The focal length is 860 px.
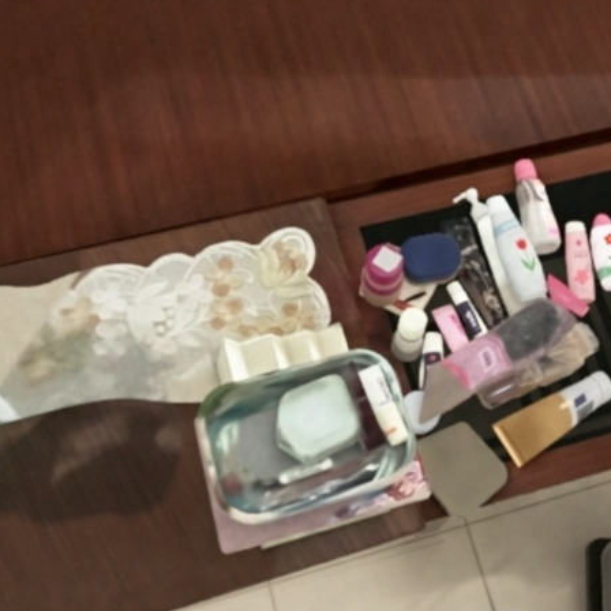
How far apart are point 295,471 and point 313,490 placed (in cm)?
2.9

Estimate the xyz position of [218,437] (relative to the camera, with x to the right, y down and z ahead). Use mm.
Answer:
(-93, 145, 953)

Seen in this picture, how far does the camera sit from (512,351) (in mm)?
1163

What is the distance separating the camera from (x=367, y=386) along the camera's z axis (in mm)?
947

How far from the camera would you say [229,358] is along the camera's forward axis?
112.3 cm

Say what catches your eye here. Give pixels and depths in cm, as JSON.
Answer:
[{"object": "blue basket", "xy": [345, 424], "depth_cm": 91.0}, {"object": "grey flat case", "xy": [443, 452], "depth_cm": 117.5}, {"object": "white gold tube", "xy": [529, 433], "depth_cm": 118.3}]

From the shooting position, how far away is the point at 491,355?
3.786 feet

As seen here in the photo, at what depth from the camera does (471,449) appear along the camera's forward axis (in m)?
1.176

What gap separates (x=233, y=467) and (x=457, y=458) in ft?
1.219

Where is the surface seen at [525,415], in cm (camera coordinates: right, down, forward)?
(31.4, 15.7, 119.2)

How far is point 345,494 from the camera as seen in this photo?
90.3cm

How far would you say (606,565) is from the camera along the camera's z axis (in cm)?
138.8

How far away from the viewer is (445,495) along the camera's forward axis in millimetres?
1154
